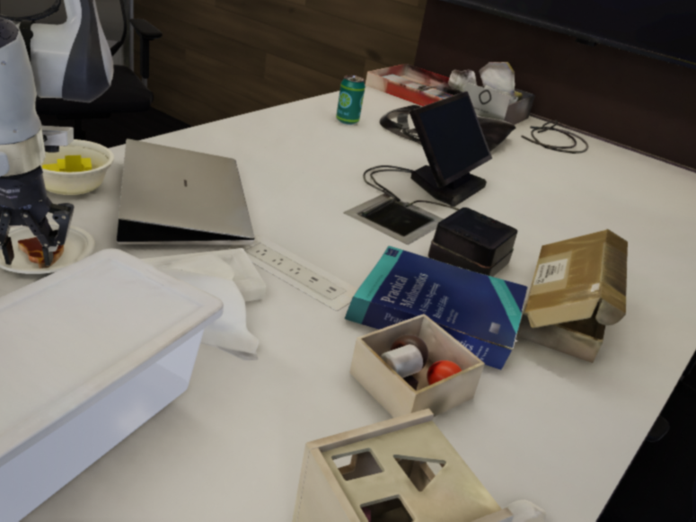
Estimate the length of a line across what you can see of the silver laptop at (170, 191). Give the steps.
Actual size ~ 23.4 cm
Edges: (121, 191), (243, 192)
Size in pixels = sqrt((243 - 121)**2 + (192 - 191)**2) = 122 px
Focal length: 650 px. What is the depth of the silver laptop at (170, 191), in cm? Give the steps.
Distance from the camera = focal length * actual size / size in pixels = 650 * 23.4 / 122 = 124.7 cm
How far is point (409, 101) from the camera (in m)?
2.055
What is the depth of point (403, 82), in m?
2.171
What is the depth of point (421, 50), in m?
2.308
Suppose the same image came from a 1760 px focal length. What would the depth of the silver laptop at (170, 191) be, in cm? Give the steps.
Distance from the camera = focal length * actual size / size in pixels = 1760 * 23.4 / 122 = 337.6 cm
